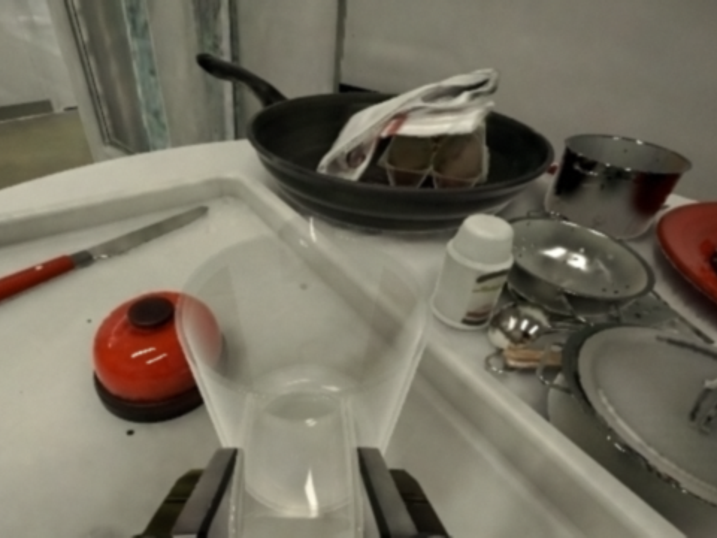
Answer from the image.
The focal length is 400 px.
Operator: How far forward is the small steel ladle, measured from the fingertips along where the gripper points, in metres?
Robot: roughly 0.136 m
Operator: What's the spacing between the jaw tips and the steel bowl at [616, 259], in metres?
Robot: roughly 0.299 m
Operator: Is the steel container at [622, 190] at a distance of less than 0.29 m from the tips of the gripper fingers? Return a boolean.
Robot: false
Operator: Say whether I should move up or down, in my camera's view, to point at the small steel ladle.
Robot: up
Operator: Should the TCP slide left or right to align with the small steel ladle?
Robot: right
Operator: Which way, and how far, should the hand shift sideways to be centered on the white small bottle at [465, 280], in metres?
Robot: right 0.099 m
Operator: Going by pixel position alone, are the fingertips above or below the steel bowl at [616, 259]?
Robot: below
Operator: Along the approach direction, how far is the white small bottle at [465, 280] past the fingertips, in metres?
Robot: roughly 0.141 m
